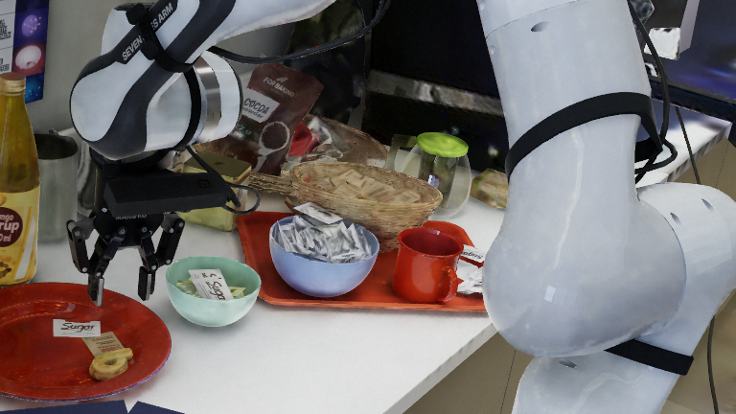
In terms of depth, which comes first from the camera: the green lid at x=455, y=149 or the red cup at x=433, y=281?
the red cup
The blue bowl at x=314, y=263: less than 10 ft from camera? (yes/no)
yes
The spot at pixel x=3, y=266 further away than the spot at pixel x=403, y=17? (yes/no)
no
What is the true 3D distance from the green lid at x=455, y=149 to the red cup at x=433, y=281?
1 ft
